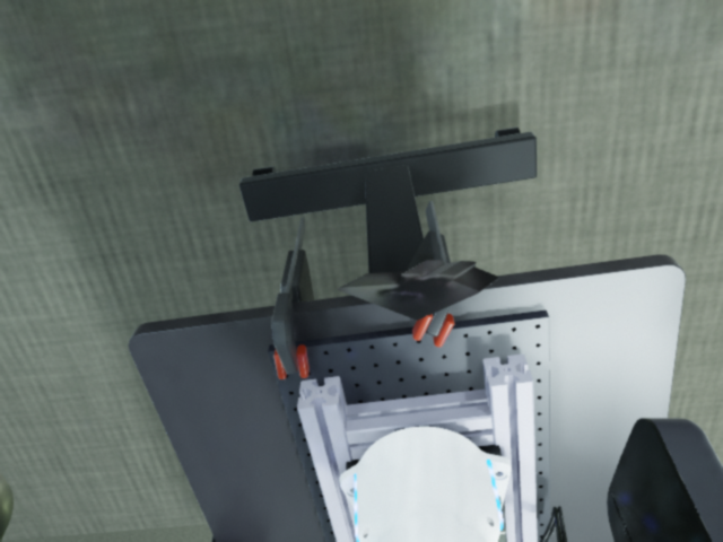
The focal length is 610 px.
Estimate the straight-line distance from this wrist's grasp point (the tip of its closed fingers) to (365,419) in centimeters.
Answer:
59.8

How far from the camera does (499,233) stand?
1423mm

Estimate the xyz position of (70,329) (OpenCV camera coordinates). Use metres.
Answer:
(-0.745, 0.149, 1.550)

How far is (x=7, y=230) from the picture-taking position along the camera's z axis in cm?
140.4

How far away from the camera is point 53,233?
140.9cm

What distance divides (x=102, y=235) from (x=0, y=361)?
51.2cm

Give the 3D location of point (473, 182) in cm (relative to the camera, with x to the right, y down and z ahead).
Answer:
(23.2, -18.3, 124.9)

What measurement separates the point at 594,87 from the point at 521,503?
89.4 cm

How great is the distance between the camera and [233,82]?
4.063ft

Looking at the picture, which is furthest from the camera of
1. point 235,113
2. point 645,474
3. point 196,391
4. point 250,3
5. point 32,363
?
point 32,363

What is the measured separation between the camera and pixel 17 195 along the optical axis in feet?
4.46

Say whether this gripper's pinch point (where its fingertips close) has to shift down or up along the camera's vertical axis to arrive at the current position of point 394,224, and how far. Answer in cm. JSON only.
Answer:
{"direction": "up", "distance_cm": 9.7}

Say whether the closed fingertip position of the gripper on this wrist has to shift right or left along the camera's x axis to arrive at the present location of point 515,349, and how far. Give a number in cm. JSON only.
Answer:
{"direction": "right", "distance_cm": 17.5}

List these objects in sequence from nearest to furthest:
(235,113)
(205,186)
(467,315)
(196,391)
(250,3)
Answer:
(467,315) < (196,391) < (250,3) < (235,113) < (205,186)

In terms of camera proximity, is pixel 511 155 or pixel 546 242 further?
pixel 546 242

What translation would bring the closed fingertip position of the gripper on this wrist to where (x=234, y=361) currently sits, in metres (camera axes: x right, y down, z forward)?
(-0.137, 0.085, 0.591)

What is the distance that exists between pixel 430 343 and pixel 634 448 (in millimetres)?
579

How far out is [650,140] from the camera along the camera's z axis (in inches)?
51.63

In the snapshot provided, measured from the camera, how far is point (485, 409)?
0.66 metres

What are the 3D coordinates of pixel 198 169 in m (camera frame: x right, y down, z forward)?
(-0.360, -0.223, 1.334)

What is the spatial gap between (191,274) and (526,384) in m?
1.03

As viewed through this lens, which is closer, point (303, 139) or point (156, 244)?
point (303, 139)

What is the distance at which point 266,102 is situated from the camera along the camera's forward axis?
1.26 metres

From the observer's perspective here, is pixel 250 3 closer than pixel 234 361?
No

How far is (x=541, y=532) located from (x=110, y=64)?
1144 mm

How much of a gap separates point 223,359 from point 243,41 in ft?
2.49

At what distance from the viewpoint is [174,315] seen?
1.53 meters
